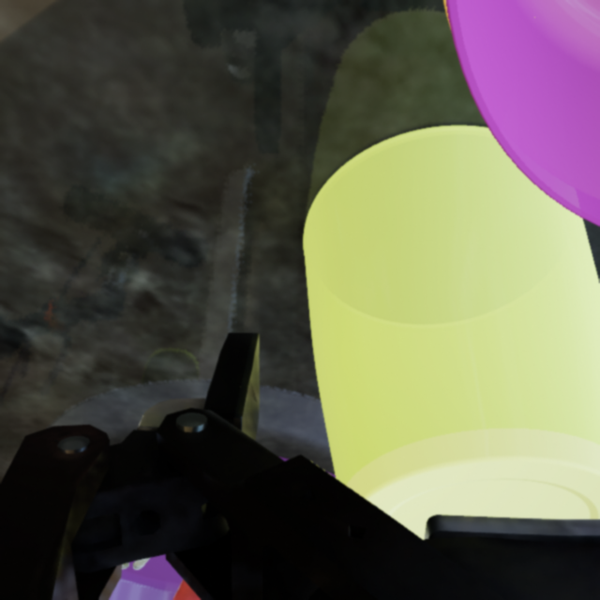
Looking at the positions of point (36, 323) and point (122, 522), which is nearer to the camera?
point (122, 522)

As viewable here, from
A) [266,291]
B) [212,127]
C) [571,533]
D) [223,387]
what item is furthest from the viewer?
[266,291]

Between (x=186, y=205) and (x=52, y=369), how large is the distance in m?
0.10

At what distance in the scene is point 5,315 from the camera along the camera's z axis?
0.22 m

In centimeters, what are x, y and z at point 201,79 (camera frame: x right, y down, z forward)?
(-2.3, -5.0, 15.3)

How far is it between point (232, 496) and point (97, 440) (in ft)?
0.09

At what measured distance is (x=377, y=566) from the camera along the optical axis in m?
0.08

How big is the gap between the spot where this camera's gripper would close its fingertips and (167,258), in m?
0.08

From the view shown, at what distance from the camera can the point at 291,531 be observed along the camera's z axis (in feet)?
0.27

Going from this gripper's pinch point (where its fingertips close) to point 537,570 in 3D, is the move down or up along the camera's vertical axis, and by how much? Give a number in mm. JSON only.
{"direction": "down", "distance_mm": 22}

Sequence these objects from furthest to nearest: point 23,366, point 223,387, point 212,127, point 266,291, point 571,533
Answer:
1. point 23,366
2. point 266,291
3. point 212,127
4. point 223,387
5. point 571,533

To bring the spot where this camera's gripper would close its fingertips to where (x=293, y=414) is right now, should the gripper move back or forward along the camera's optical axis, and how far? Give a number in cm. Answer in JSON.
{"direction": "forward", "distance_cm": 8.7}

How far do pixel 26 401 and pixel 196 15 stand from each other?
0.17m

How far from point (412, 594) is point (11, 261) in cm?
16.4

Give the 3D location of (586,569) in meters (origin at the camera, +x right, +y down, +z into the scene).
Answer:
(0.038, 0.036, 0.089)

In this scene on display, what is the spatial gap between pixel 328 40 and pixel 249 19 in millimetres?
17

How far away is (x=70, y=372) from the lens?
23.9 centimetres

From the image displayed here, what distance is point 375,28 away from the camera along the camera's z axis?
0.14 m

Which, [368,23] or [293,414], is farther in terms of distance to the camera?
[293,414]

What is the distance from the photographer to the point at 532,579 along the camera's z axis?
0.281 ft

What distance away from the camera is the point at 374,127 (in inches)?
6.36

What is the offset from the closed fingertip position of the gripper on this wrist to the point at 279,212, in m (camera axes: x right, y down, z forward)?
(-0.038, -0.037, 0.013)

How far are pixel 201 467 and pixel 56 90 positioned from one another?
102 millimetres

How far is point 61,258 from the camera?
19.7 cm

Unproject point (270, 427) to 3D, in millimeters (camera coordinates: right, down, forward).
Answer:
(-12, 50, 264)

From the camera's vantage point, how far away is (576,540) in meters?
0.09

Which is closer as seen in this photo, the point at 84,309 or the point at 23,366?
the point at 84,309
